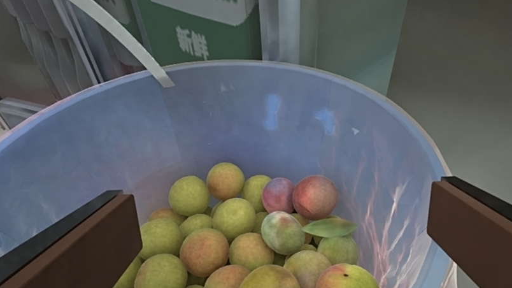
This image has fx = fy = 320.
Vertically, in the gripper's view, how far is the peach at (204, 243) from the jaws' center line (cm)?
down: 12.1

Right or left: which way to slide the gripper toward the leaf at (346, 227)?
right

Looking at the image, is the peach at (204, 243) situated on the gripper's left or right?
left

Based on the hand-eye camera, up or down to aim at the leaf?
down

